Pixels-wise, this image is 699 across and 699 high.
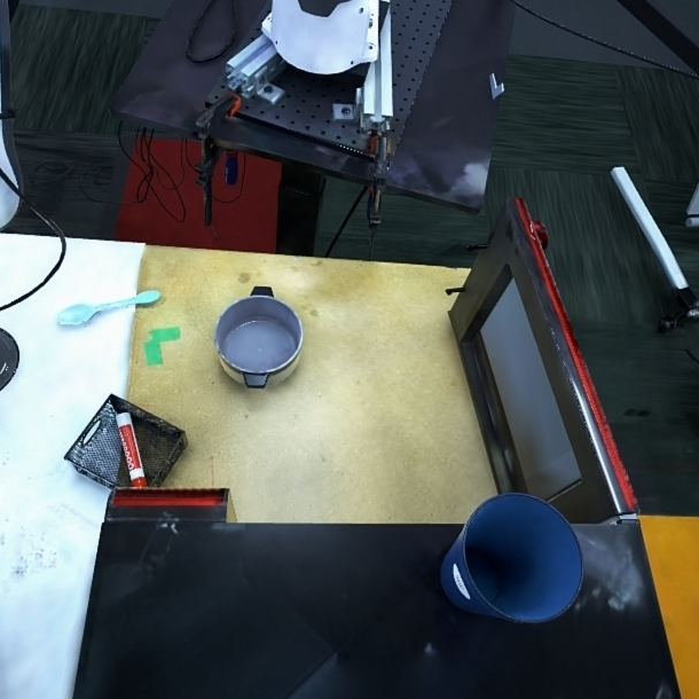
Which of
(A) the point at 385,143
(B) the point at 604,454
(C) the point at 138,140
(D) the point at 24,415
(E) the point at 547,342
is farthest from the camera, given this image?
(C) the point at 138,140

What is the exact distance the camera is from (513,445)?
80.0 cm

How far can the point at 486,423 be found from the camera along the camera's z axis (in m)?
0.860

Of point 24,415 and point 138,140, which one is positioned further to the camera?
point 138,140

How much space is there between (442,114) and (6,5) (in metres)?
0.678

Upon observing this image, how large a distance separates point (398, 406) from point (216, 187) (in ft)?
4.332

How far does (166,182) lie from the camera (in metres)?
1.938

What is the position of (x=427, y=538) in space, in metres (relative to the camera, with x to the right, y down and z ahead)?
(0.069, 0.166, 0.530)

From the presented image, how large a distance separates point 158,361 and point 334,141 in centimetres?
43.1

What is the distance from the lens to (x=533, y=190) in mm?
2096

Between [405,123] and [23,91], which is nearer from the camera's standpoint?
[405,123]

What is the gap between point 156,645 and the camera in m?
0.468

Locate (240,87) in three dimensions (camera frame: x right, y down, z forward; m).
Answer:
(-0.175, -0.419, 0.966)

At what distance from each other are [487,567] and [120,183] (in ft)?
5.846

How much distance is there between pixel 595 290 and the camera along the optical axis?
1933 millimetres

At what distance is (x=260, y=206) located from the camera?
193.6cm

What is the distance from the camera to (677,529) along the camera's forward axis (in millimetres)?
1609
